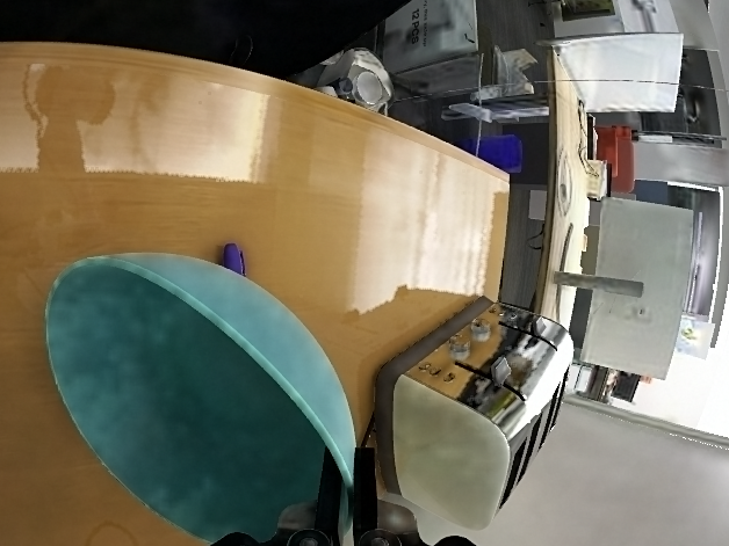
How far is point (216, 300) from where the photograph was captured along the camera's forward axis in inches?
3.56

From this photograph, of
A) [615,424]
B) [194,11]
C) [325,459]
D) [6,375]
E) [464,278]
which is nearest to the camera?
[325,459]

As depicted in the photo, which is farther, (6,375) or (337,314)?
(337,314)

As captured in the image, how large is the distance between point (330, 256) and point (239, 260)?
0.326 feet

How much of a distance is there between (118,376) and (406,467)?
14.32 inches

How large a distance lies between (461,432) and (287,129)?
33.7 centimetres

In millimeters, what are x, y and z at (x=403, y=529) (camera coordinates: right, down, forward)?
(12, 77, 80)

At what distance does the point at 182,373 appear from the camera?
0.183m

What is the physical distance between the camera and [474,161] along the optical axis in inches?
18.72

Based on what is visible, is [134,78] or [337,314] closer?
[134,78]

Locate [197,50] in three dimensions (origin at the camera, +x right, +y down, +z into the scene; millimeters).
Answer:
(-201, -270, 310)

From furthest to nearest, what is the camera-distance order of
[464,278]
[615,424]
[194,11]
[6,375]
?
[615,424] > [464,278] > [194,11] > [6,375]

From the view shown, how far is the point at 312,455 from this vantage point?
0.167m

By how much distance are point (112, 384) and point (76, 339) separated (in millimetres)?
42

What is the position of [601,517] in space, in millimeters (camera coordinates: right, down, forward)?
(428, 439, 382)

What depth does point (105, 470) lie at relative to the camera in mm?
184

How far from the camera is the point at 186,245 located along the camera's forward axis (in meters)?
0.222

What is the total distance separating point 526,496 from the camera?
1.566 feet

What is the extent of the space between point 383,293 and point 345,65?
0.975 meters

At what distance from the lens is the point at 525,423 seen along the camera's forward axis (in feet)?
1.030

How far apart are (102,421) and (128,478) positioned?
0.127ft

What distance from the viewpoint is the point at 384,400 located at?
0.383 meters
